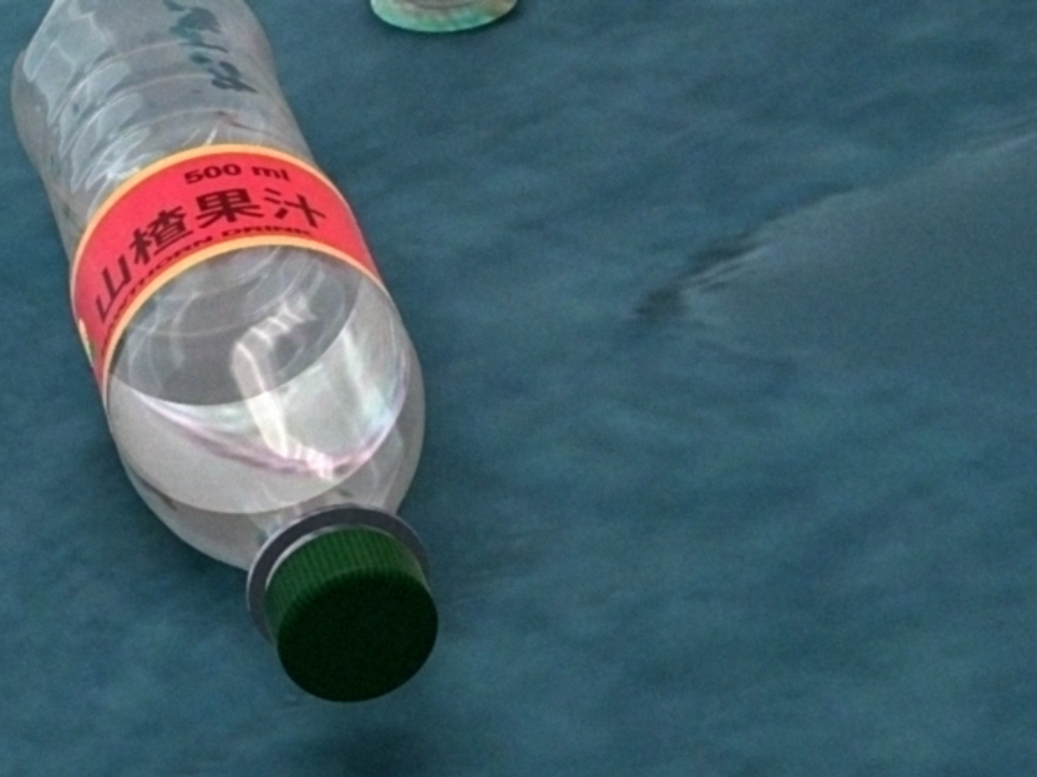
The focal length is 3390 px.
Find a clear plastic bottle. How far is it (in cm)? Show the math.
Pixel: (229, 314)
Opposite edges: (87, 352), (365, 244)
Span in the image = sqrt((365 - 87)^2 + (352 - 244)^2) = 298 px
Physical span: about 6.0 cm
Depth = focal length * physical span / span in the image = 3390 * 6.0 / 298 = 68.3 cm
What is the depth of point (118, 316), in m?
0.669
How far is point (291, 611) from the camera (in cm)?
59.8
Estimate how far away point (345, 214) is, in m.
0.696
